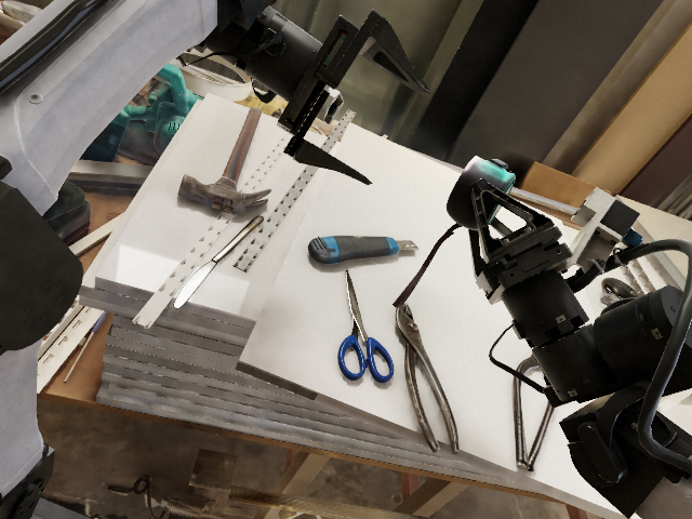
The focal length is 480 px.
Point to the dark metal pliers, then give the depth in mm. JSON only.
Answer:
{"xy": [406, 330], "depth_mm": 591}

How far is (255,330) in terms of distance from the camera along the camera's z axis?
51.9cm

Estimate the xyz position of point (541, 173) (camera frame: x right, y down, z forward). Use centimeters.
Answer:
(80.4, -35.4, 198.5)

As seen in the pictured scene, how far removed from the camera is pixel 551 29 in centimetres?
165.6

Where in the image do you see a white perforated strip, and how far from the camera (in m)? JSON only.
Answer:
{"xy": [224, 218], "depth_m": 0.654}

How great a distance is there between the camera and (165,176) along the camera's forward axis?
0.675 m

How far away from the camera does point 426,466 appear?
74.5 centimetres

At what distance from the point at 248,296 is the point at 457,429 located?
0.281m

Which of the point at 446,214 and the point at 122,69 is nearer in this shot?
the point at 122,69

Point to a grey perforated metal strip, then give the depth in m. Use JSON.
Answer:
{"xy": [296, 187], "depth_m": 0.774}

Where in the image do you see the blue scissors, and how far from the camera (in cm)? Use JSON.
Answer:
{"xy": [353, 342], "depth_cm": 54.9}

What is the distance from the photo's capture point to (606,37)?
5.476ft

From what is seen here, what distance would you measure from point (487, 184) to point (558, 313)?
12.9 centimetres

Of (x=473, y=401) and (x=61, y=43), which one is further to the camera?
(x=473, y=401)

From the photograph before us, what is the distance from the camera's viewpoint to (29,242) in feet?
0.801

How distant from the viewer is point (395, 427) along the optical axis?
50.6cm

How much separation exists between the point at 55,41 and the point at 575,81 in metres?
1.900

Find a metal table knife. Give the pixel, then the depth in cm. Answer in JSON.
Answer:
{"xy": [196, 283], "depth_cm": 55.6}

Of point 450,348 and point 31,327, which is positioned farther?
point 450,348

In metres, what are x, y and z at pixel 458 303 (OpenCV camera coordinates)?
(0.161, 0.063, 0.689)

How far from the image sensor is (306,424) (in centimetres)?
68.4

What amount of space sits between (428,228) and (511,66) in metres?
1.227
